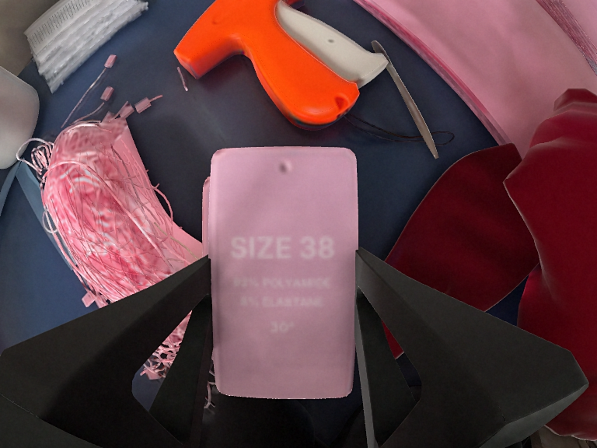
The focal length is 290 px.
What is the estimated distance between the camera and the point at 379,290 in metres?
0.06

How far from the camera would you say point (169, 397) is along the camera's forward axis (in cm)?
6.8

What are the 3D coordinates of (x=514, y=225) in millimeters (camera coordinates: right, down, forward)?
(132, 1, 140)

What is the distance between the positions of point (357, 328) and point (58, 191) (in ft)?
0.57

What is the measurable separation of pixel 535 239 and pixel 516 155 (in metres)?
0.06

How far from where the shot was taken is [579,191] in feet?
0.26

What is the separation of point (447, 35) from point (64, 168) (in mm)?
266

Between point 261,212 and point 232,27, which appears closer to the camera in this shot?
point 261,212

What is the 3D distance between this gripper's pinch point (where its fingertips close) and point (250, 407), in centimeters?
8.7

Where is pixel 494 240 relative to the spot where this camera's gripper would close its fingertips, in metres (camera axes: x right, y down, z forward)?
(0.121, -0.005, 0.042)

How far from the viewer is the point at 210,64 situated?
5.93 inches

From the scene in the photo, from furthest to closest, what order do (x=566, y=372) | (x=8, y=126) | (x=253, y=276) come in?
(x=8, y=126) > (x=253, y=276) > (x=566, y=372)

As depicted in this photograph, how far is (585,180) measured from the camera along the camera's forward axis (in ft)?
0.25

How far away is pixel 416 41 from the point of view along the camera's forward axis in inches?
6.10

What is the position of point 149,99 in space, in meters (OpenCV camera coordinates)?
(-0.095, -0.079, 0.154)

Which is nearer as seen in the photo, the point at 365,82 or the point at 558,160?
the point at 558,160

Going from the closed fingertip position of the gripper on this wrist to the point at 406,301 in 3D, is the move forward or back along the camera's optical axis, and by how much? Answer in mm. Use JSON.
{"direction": "back", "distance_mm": 50}

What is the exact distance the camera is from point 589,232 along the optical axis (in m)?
0.07

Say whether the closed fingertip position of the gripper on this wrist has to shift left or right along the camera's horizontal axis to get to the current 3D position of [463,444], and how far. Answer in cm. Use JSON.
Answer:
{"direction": "right", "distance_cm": 2.7}

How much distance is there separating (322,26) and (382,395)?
18.6 cm

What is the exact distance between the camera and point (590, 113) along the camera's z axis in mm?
86

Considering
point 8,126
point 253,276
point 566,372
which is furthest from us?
point 8,126

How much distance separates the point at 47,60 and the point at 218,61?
0.16 metres

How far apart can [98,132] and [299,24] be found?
142mm

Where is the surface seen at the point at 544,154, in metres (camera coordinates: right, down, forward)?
(0.116, -0.033, 0.097)

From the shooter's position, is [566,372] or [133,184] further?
[133,184]

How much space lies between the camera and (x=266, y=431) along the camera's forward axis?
0.12 meters
